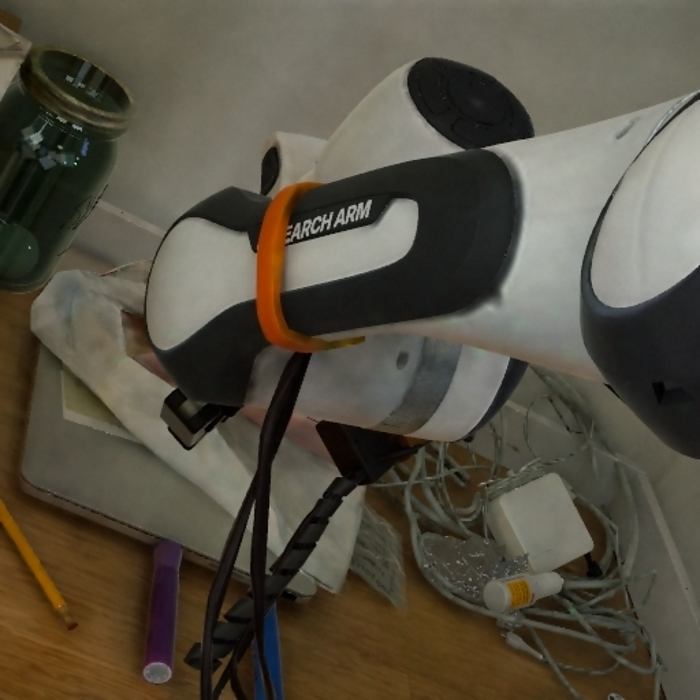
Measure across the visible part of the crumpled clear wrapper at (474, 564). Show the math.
Real size ≈ 4.7 cm
Edges: (470, 595), (478, 537)
Size in pixels = √((478 − 470)² + (595 − 537)²) = 59 px
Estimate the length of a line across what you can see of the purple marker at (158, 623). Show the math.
Real size ≈ 1.7 cm
Edges: (147, 623), (176, 625)
Size in pixels = √((176 − 147)² + (625 − 623)²) = 29 px
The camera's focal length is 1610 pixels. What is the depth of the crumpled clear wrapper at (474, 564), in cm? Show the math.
Distance = focal length × real size ÷ size in pixels = 1610 × 4.7 ÷ 59 = 128.3 cm
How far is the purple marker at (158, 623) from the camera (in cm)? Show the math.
Distance = focal length × real size ÷ size in pixels = 1610 × 1.7 ÷ 29 = 94.4 cm
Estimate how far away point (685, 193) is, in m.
0.36
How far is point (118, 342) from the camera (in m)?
1.11
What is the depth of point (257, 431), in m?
1.14
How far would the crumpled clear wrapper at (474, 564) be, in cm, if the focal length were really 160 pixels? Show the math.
Distance = focal length × real size ÷ size in pixels = 160 × 4.7 ÷ 59 = 12.7 cm
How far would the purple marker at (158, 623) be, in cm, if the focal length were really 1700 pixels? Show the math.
Distance = focal length × real size ÷ size in pixels = 1700 × 1.7 ÷ 29 = 99.7 cm
